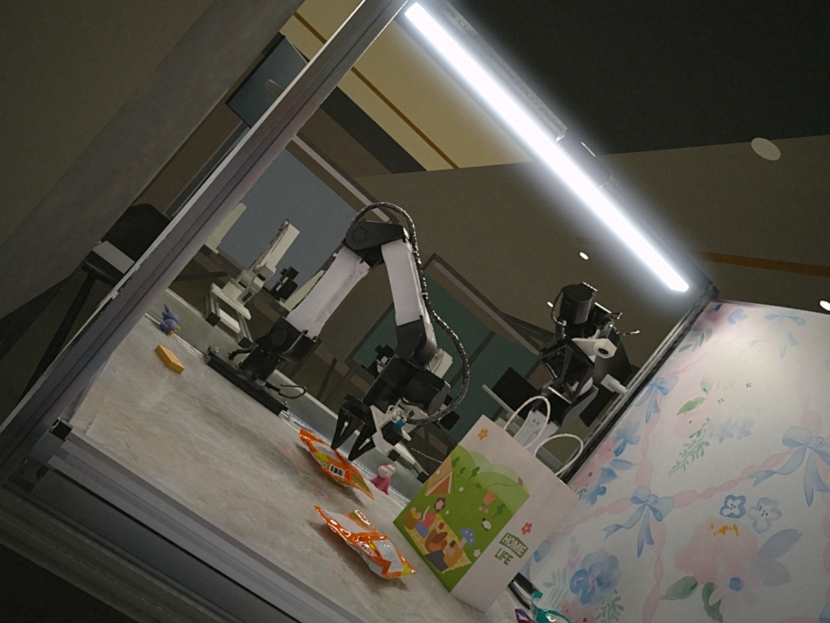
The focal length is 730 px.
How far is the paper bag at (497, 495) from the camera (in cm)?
132.8
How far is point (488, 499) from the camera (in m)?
1.286
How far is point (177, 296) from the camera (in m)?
1.951
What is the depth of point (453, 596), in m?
1.231
